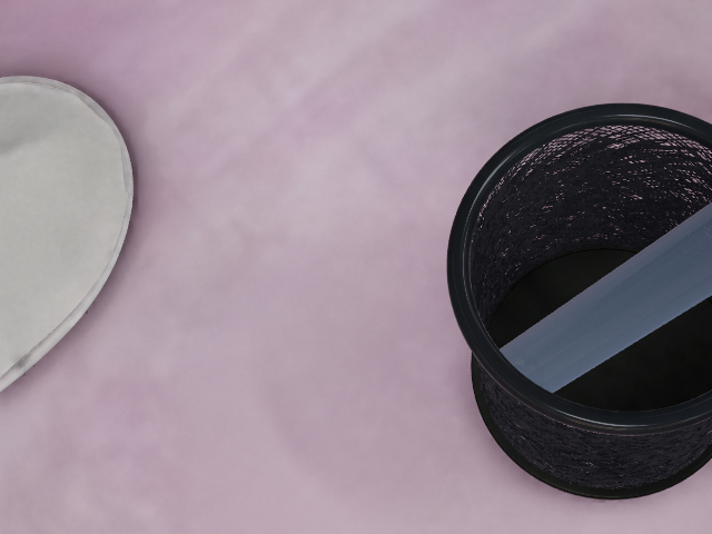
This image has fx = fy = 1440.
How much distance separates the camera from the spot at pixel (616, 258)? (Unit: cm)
47 centimetres

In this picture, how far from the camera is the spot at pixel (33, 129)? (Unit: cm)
49 centimetres

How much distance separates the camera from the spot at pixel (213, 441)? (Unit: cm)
46 centimetres

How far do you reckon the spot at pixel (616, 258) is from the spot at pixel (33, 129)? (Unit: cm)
20 centimetres

